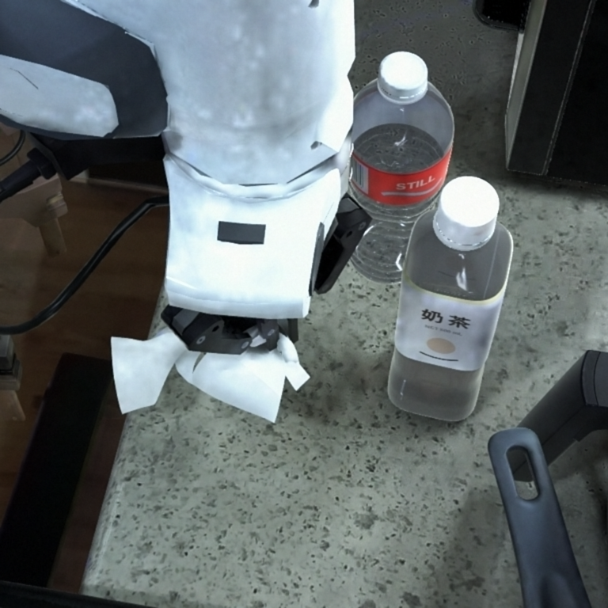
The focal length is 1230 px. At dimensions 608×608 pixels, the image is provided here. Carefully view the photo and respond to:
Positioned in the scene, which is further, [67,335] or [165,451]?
[67,335]

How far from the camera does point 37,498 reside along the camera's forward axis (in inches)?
62.50

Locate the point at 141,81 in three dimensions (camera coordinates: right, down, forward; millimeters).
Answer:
(-63, -87, 479)

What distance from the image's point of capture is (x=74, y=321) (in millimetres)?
1828

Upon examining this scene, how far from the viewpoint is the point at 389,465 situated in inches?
31.23

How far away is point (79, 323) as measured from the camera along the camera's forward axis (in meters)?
1.827

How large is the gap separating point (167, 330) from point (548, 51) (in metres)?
0.303

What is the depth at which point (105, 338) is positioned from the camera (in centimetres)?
181.4

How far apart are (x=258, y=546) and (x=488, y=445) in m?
0.196

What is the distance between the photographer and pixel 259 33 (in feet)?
1.490

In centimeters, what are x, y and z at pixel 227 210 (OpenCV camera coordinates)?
(-3.4, -4.1, 54.2)

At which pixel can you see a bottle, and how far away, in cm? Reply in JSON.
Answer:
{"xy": [433, 305], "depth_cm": 67.8}

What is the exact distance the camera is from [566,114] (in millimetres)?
813

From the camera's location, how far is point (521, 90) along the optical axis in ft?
2.656

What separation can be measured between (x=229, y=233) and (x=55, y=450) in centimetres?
114.3

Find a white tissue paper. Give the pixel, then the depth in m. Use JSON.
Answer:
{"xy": [147, 365], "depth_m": 0.764}

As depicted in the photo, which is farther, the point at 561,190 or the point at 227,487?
the point at 561,190

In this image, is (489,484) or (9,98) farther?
(489,484)

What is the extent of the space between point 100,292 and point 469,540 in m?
1.171
